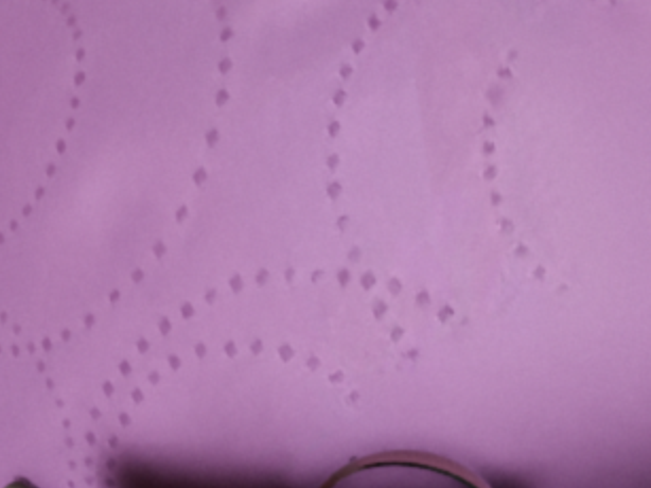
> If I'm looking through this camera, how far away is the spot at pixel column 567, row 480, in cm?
14.0 cm
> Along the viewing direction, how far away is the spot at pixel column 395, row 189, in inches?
5.9 in
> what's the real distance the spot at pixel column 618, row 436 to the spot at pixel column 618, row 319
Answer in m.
0.038 m
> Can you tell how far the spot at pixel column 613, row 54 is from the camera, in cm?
13.9 cm
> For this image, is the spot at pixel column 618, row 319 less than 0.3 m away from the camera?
yes
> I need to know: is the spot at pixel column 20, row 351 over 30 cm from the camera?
no
